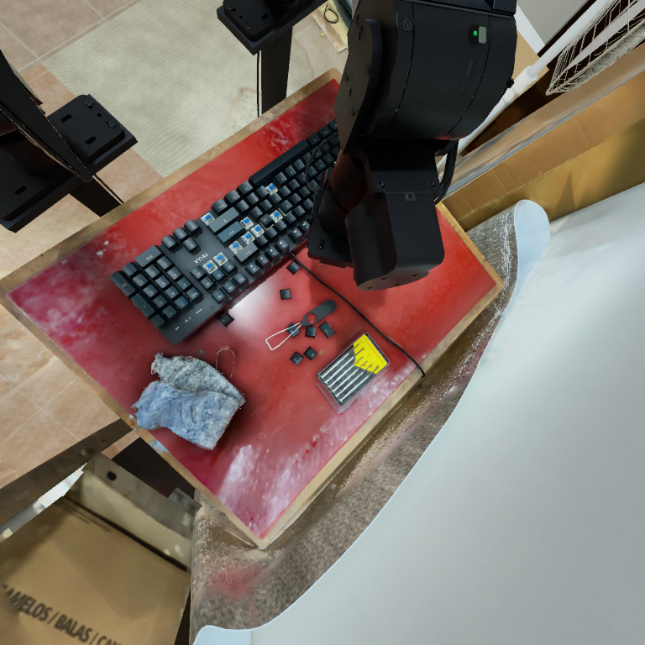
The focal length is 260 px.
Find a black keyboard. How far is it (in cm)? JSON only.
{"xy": [215, 276], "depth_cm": 37.3}
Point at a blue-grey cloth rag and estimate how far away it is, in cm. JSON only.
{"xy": [185, 395], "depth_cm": 34.7}
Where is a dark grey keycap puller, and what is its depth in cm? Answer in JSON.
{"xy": [319, 312], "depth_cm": 43.8}
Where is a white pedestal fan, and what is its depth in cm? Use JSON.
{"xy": [518, 89], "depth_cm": 75.6}
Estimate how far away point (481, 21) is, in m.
0.121
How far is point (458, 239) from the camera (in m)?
0.521
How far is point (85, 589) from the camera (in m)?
0.313
